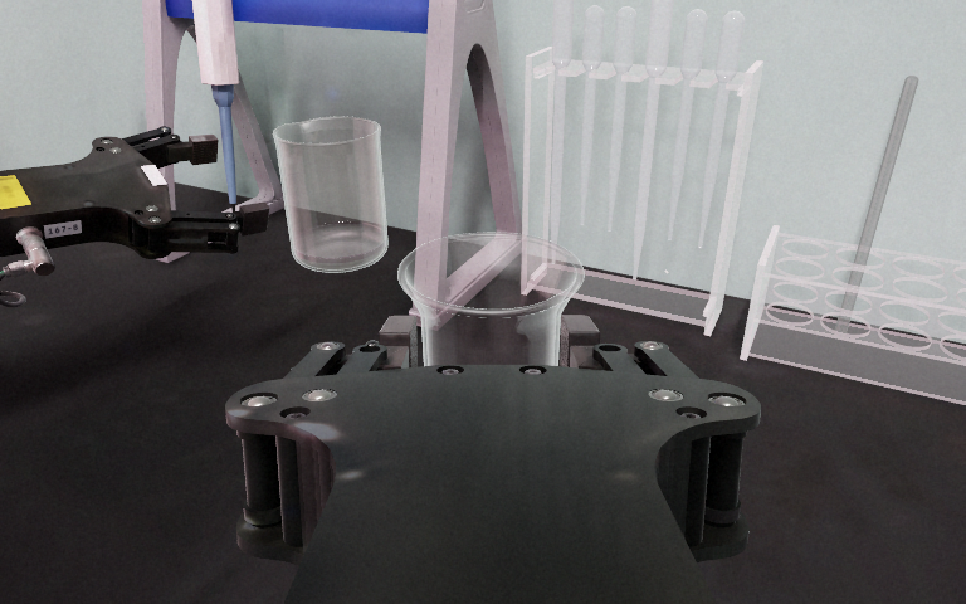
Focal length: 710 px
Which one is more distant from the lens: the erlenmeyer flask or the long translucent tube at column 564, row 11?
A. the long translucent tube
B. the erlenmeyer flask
A
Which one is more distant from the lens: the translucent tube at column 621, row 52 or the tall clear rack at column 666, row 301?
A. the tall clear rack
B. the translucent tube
A
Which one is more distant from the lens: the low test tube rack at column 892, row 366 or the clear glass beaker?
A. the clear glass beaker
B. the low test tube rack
A
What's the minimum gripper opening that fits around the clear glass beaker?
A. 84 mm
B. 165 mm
A
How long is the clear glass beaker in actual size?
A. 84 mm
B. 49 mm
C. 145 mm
C
